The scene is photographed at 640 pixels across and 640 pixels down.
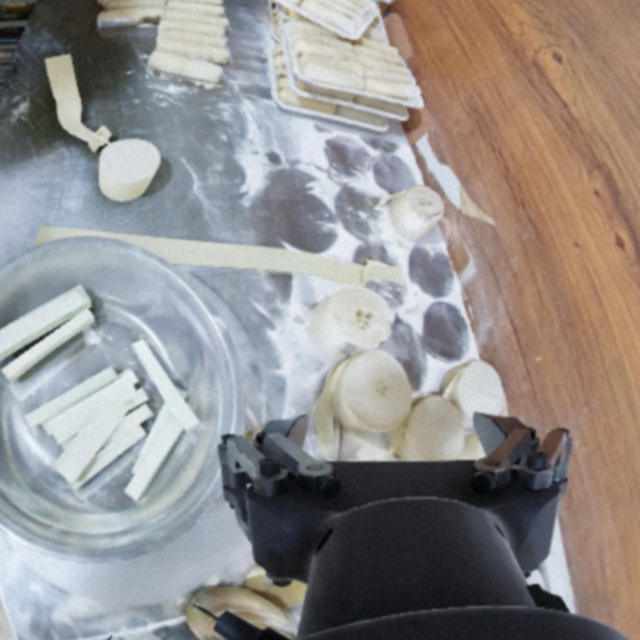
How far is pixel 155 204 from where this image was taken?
0.424 m

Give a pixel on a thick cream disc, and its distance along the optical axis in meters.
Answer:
(370,392), 0.424 meters

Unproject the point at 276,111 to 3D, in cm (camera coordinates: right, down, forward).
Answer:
(-6.6, -28.1, 54.3)

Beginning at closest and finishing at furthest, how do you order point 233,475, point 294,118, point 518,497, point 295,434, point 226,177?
point 518,497, point 233,475, point 295,434, point 226,177, point 294,118

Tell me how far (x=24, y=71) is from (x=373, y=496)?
22.93 inches

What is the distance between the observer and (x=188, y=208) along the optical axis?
44.0 centimetres

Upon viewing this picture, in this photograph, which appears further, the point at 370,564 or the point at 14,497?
the point at 14,497

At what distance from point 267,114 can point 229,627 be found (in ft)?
1.883

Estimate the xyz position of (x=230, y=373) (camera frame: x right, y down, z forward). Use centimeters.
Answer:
(-7.0, 4.2, 33.5)

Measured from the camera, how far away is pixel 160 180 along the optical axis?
0.434 metres

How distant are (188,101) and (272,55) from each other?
0.527 ft

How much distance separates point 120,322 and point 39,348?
8.3 cm

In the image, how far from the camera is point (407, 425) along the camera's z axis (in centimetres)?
43.4

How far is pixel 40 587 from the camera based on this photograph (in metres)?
0.262

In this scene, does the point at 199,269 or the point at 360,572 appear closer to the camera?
the point at 360,572

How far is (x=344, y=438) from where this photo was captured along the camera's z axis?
1.430 ft

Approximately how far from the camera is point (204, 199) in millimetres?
452

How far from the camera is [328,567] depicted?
0.076 m
